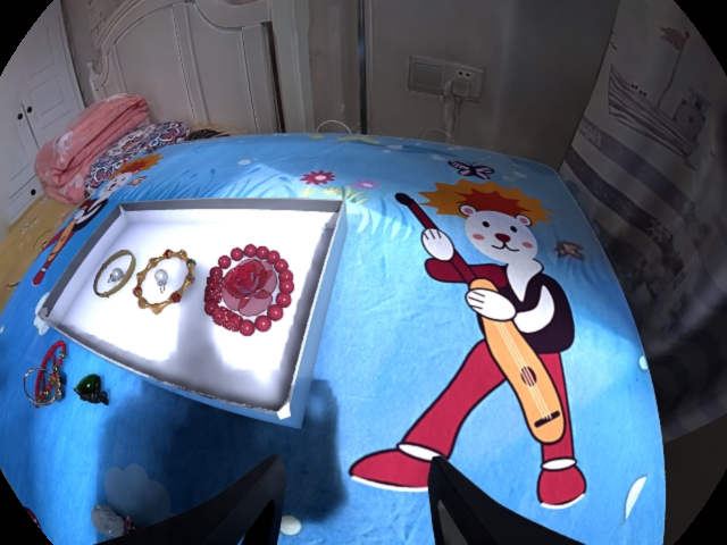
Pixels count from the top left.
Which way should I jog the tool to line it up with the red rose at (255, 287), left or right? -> left
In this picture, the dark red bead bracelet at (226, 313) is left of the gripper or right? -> left
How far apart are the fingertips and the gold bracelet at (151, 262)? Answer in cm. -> 26.3 centimeters
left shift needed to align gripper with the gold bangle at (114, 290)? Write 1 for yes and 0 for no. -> 1
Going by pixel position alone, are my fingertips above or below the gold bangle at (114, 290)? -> below
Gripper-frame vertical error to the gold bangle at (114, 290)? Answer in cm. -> up: 2.5 centimeters
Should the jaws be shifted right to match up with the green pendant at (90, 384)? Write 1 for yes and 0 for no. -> 0
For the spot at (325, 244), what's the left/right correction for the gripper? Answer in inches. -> left: 1.2 inches
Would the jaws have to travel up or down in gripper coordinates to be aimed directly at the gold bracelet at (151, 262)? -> up
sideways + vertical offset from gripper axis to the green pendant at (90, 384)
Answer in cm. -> left: 21.5 centimeters; down: 3.5 centimeters
